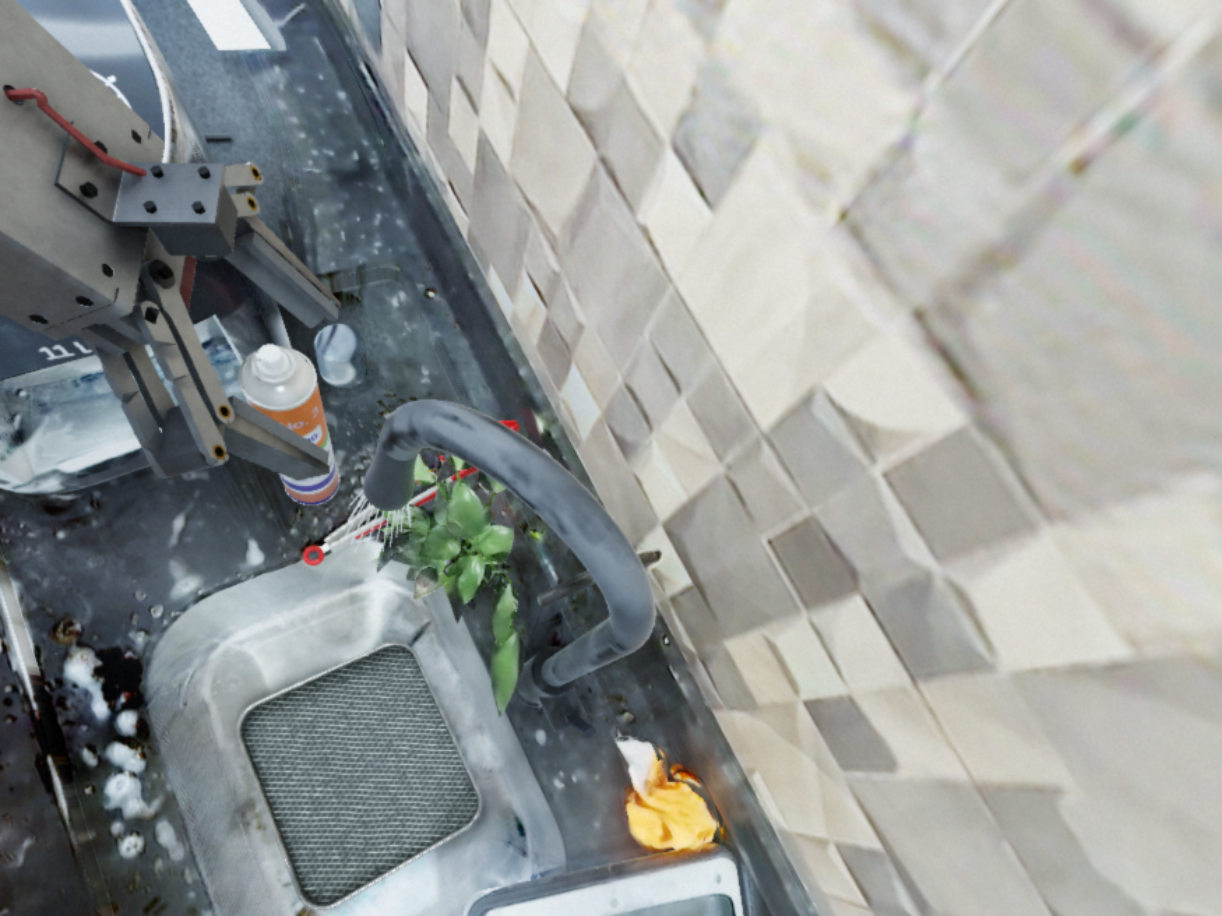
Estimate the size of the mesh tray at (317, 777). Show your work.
True size ≈ 25.6 cm
Opposite edges: (313, 676), (400, 869)
Apparent size = √((400 − 313)² + (869 − 676)²) = 212 px
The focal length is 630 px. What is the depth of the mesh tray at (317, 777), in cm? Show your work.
Depth = focal length × true size / apparent size = 630 × 25.6 / 212 = 76.1 cm
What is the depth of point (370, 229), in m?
0.79
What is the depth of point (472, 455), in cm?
32.2
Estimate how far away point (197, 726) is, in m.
0.70
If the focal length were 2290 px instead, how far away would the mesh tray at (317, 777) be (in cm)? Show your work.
Depth = focal length × true size / apparent size = 2290 × 25.6 / 212 = 276.5 cm
